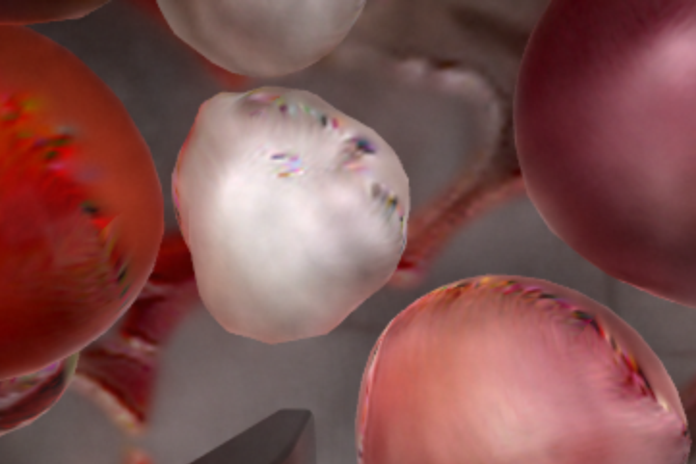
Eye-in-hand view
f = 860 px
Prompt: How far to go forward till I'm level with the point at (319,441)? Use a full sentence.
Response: For the fingertips to be even with the point at (319,441), the arm must advance 0.9 inches.

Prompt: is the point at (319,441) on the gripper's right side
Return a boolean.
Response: False

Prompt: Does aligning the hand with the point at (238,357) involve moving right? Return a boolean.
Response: False

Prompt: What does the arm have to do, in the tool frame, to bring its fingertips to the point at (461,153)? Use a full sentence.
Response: The TCP reaches the point at (461,153) after a tool-frame translation of 0.3 inches to the left, 1.3 inches up and 0.7 inches forward.

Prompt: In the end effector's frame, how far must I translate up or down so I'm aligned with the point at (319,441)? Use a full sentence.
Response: The TCP, moving up or down in gripper coordinates to center on the point at (319,441), needs to go 0.5 inches down.

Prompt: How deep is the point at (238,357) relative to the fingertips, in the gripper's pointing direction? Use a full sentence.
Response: The forward distance from the fingertips along the tool axis to the point at (238,357) is 0.8 inches.

